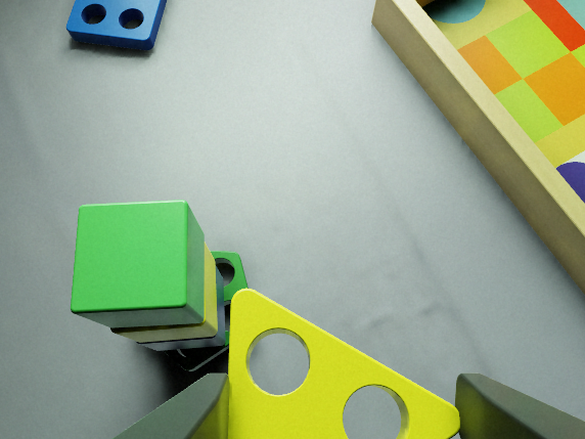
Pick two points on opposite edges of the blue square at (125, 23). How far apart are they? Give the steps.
True size ≈ 4.7 cm
Opposite edges: (66, 23), (160, 23)
Size in pixels = 160 − 66 = 94 px
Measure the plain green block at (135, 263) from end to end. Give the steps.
True size ≈ 3.6 cm
Opposite edges: (73, 263), (204, 263)
Size in pixels = 204 − 73 = 131 px
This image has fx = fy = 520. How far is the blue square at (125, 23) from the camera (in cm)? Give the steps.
Distance = focal length × true size ÷ size in pixels = 520 × 4.7 ÷ 94 = 26.0 cm
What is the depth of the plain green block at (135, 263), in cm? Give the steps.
Distance = focal length × true size ÷ size in pixels = 520 × 3.6 ÷ 131 = 14.3 cm
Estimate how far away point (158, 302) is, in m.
0.129
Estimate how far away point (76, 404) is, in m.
0.214
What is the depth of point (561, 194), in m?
0.212
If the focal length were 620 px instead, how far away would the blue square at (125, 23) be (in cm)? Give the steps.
Distance = focal length × true size ÷ size in pixels = 620 × 4.7 ÷ 94 = 31.0 cm
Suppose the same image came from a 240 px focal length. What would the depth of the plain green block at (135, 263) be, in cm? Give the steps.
Distance = focal length × true size ÷ size in pixels = 240 × 3.6 ÷ 131 = 6.6 cm
